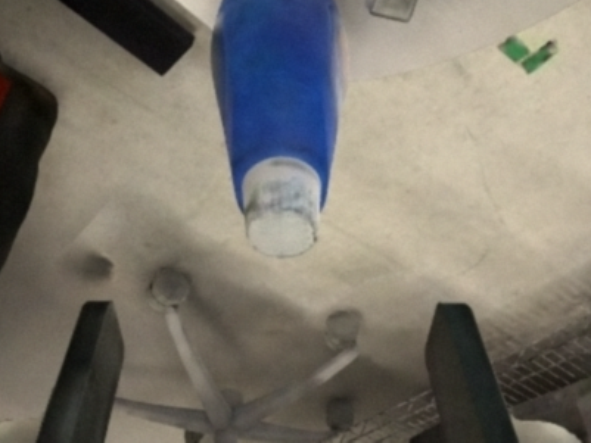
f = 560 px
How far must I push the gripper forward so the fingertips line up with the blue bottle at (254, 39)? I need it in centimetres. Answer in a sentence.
In the gripper's forward direction, the gap from the tips to the blue bottle at (254, 39) measures 8.2cm.
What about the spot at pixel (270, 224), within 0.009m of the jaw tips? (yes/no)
no
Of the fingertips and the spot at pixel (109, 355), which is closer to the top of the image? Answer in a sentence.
The fingertips are nearer the top of the image than the spot at pixel (109, 355).
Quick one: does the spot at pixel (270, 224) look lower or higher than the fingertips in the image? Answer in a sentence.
The spot at pixel (270, 224) is higher in the image.
